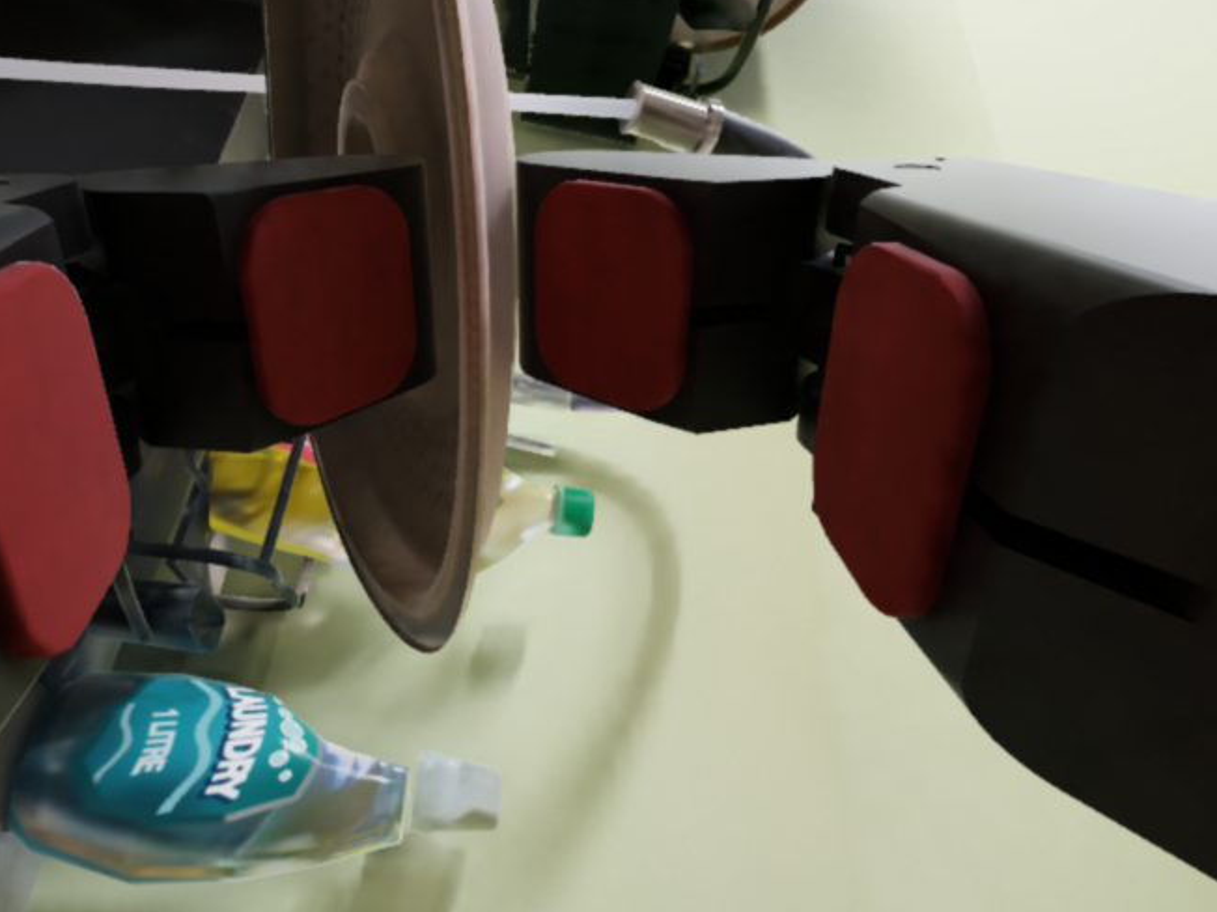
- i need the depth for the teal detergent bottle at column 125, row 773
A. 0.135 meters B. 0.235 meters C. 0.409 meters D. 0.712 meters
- C.
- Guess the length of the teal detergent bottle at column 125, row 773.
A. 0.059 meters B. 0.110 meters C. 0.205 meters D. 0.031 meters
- C.
